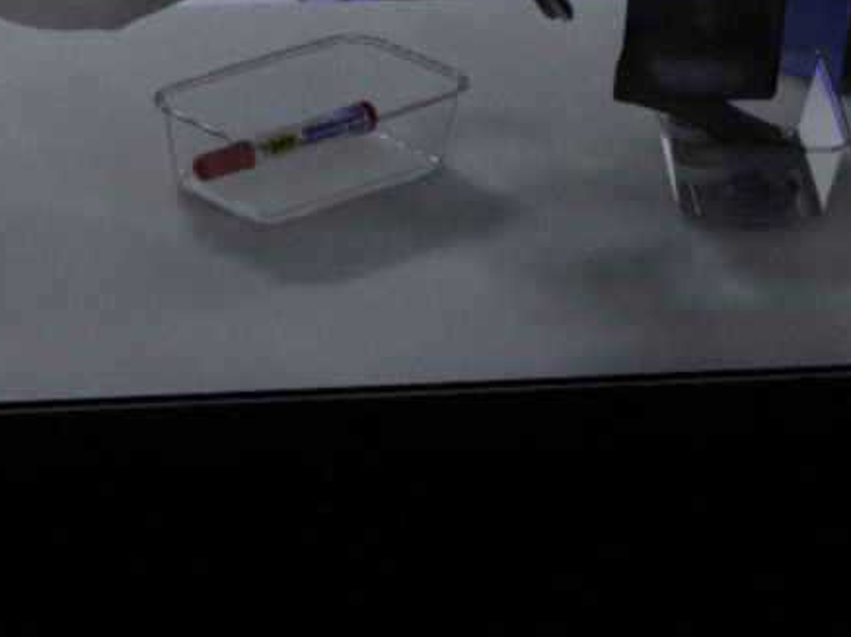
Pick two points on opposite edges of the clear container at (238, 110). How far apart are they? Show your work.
Physical size ≈ 18.9 cm
Edge pixels: (171, 168), (467, 81)
Size in pixels = √((467 - 171)² + (168 - 81)²) = 309 px
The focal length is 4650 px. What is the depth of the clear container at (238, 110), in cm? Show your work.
Distance from the camera = focal length · physical size / size in pixels = 4650 · 18.9 / 309 = 284.4 cm
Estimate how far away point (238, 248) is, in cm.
266.2
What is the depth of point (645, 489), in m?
2.553
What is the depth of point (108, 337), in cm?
254.5
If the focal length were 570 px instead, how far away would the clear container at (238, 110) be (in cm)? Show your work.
Distance from the camera = focal length · physical size / size in pixels = 570 · 18.9 / 309 = 34.9 cm
